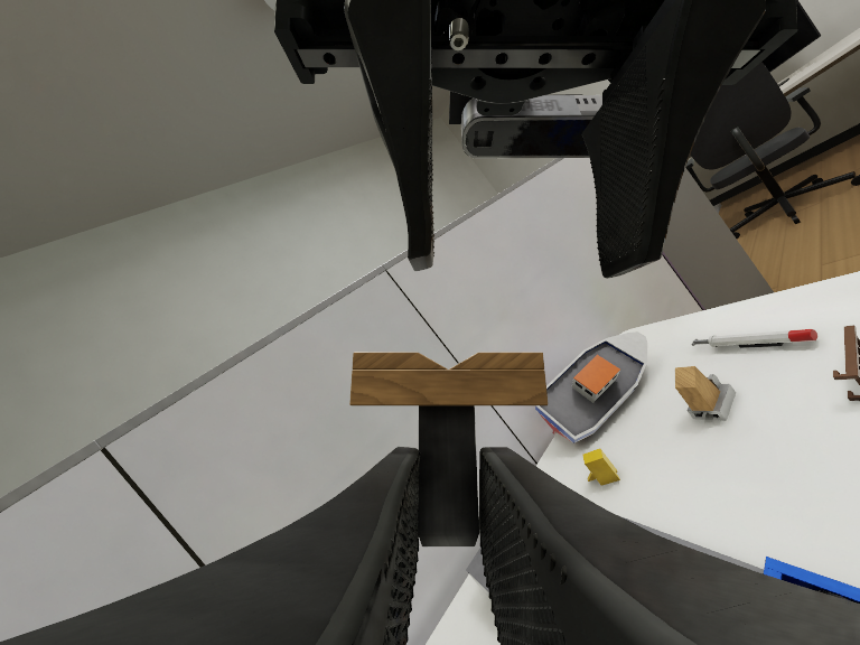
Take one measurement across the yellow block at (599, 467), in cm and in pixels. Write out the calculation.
Physical size ≈ 4.5 cm
Edges: (594, 450), (605, 484)
Apparent size = √((605 - 594)² + (484 - 450)²) = 36 px
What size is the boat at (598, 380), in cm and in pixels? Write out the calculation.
Physical size ≈ 23.4 cm
Edges: (551, 428), (643, 335)
Apparent size = √((643 - 551)² + (428 - 335)²) = 131 px
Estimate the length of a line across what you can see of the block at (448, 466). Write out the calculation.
Physical size ≈ 4.0 cm
Edges: (448, 369), (448, 546)
Apparent size = 546 - 369 = 177 px
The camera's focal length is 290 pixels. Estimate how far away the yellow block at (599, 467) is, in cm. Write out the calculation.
Distance from the camera = focal length · physical size / apparent size = 290 · 4.5 / 36 = 36.2 cm
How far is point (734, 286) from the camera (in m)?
1.303
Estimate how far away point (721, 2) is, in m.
0.075
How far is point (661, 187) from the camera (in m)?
0.084
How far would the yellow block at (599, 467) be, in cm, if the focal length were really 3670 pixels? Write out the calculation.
Distance from the camera = focal length · physical size / apparent size = 3670 · 4.5 / 36 = 458.8 cm
